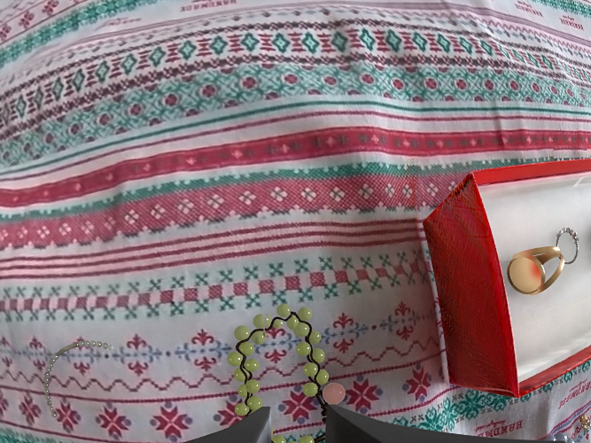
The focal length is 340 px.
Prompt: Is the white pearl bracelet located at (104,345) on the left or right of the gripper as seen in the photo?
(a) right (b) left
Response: b

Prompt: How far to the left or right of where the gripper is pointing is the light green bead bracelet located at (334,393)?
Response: Right: 1.7 cm

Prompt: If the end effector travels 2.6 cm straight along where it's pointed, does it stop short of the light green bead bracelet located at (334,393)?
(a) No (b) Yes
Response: b

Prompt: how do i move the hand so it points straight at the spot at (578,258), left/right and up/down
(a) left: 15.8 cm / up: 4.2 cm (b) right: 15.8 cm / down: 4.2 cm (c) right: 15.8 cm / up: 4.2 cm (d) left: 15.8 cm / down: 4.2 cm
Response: c

